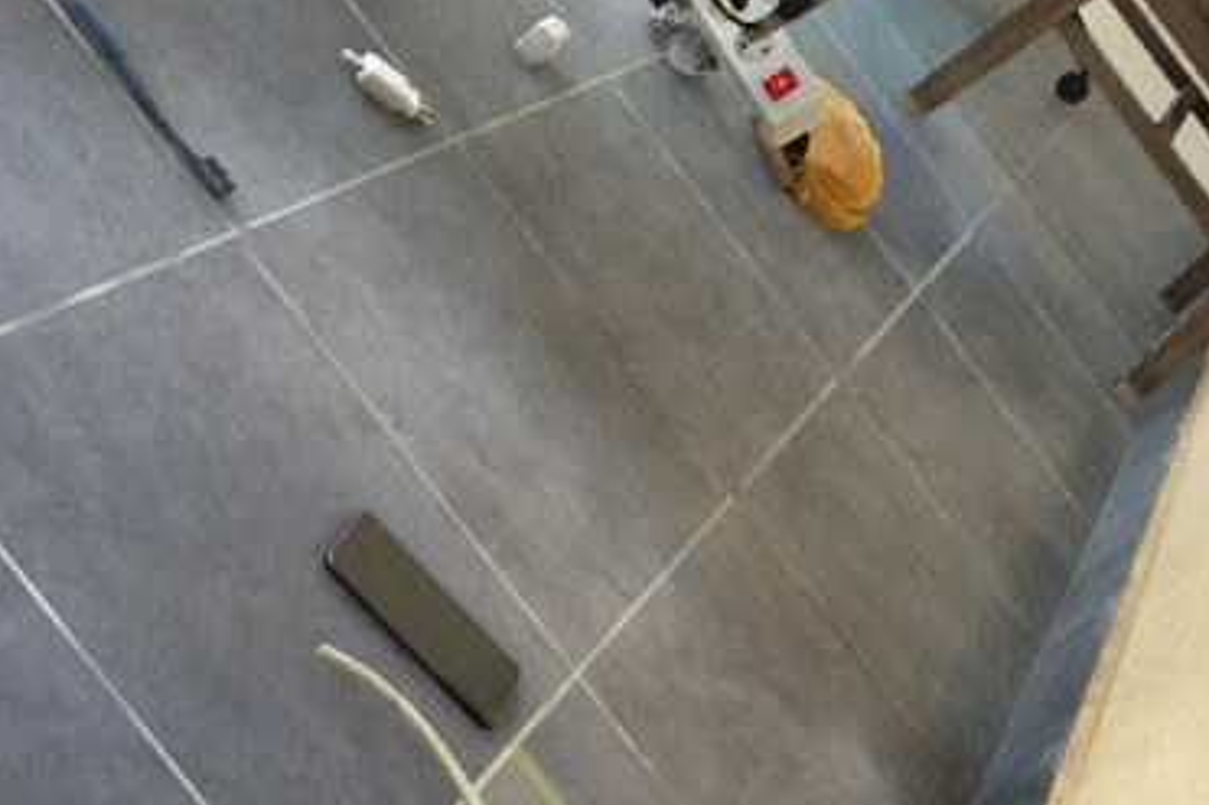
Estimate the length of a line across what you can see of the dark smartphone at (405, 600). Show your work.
Actual span ≈ 16.0 cm
Opposite edges: (341, 534), (504, 703)
Apparent span = √((504 - 341)² + (703 - 534)²) = 235 px
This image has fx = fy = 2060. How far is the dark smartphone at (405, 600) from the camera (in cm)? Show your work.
Depth = focal length · actual span / apparent span = 2060 · 16.0 / 235 = 140.3 cm
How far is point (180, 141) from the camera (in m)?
1.47
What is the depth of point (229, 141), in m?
1.54
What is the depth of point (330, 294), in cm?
153.0
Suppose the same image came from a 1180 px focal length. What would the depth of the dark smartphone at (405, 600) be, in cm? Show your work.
Depth = focal length · actual span / apparent span = 1180 · 16.0 / 235 = 80.3 cm
